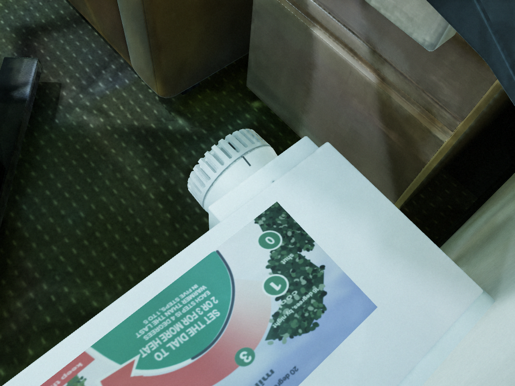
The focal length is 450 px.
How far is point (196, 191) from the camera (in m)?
0.284
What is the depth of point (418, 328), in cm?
22.5
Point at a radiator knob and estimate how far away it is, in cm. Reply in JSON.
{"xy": [248, 143], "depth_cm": 27.9}
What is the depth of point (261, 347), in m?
0.215
